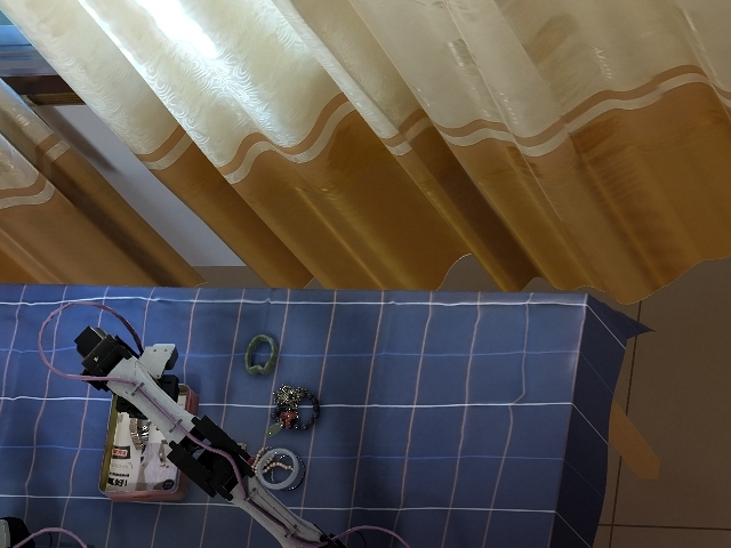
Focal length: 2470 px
The z-distance from the camera to the silver metal band watch seen at (137, 442) is 4.45m.
The green jade bracelet seen at (265, 371) has a depth from the camera of 4.42m.
The white jade bangle seen at (295, 469) is at a depth of 4.31m.
From the lens, the metal tin box seen at (179, 492) is about 4.37m away.
